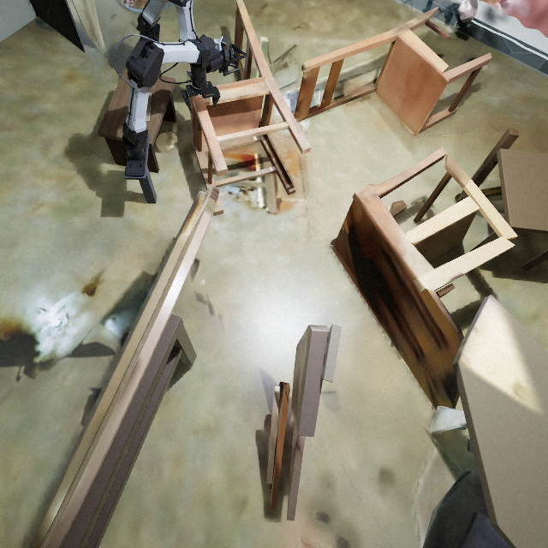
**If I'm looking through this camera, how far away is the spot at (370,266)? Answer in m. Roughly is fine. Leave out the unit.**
1.8

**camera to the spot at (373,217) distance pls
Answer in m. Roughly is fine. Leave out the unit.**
1.6

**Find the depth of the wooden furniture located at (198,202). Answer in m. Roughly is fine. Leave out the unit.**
1.5

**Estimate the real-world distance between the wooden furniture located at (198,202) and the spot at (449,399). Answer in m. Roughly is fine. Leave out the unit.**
1.2

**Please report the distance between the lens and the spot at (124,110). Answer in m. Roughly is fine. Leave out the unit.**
1.9

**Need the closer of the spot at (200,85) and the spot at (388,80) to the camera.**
spot at (200,85)

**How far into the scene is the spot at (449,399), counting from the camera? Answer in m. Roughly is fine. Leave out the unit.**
1.7

